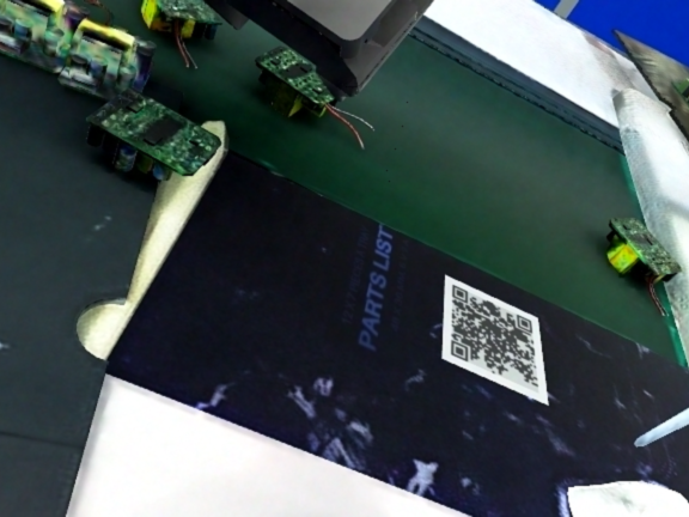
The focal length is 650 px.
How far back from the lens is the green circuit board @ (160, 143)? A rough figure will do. ~27 centimetres.
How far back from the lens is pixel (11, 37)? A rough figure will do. ~30 centimetres.
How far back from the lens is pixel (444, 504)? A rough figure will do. ~24 centimetres.
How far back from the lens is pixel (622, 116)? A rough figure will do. ~62 centimetres.
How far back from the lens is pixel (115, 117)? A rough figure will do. ~27 centimetres.
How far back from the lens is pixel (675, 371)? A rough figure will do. ~37 centimetres.
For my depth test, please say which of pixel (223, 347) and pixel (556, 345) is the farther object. Pixel (556, 345).
